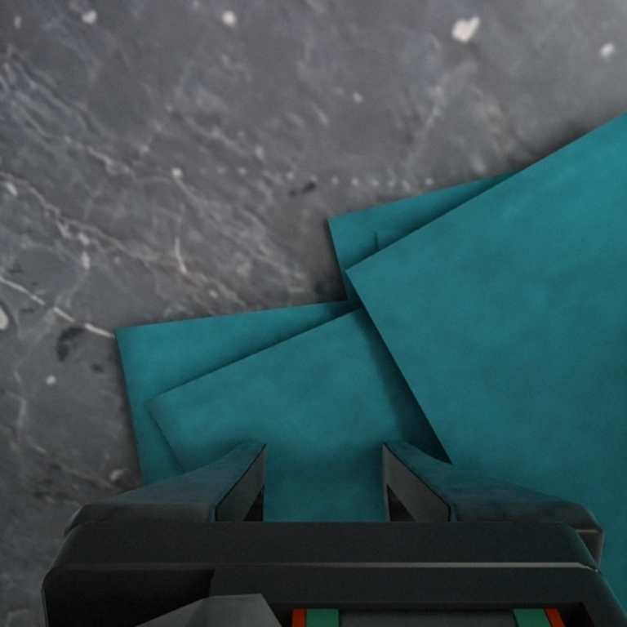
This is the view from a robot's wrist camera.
[request] What's the z-distance of the spot at pixel (67, 625) from the camera?
[reply] Measured from the camera, the spot at pixel (67, 625) is 0.086 meters away.
[request] What's the z-distance of the spot at pixel (558, 64) from the camera?
[reply] Measured from the camera, the spot at pixel (558, 64) is 0.161 meters away.
[request] What's the z-distance of the spot at pixel (58, 25) from the camera?
[reply] Measured from the camera, the spot at pixel (58, 25) is 0.157 meters away.
[request] What's the z-distance of the spot at pixel (589, 576) from the camera?
[reply] Measured from the camera, the spot at pixel (589, 576) is 0.082 meters away.
[request] What's the z-distance of the spot at pixel (211, 67) from the camera?
[reply] Measured from the camera, the spot at pixel (211, 67) is 0.160 meters away.
